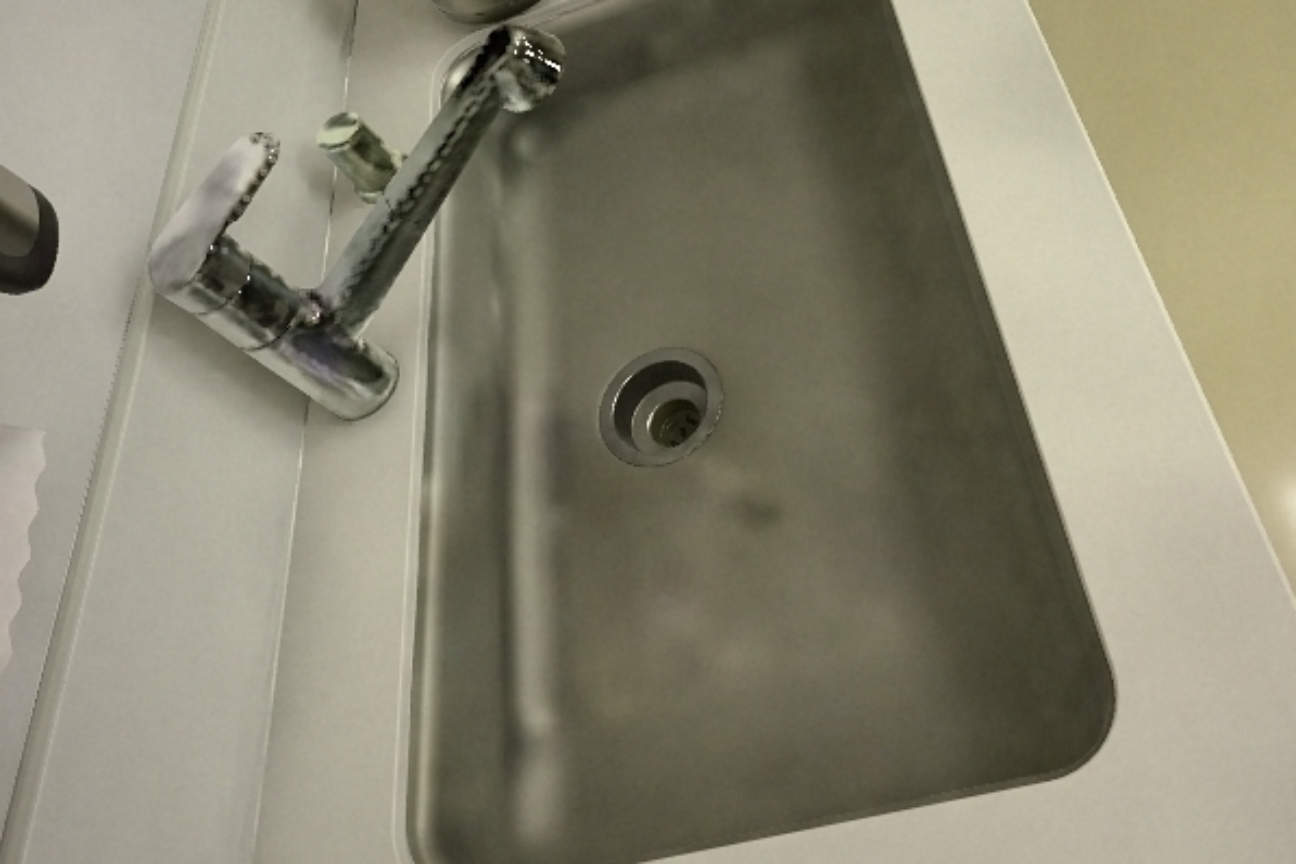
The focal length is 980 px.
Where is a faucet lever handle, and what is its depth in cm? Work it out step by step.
Pixel: (194, 276)
Opposite edges: (171, 299), (277, 157)
Apparent size = √((277 − 171)² + (299 − 157)²) = 177 px
Real size ≈ 10.7 cm
Distance from the camera = focal length × real size / apparent size = 980 × 10.7 / 177 = 59.2 cm
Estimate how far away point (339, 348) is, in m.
0.687
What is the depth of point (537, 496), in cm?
81.6
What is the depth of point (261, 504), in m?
0.678
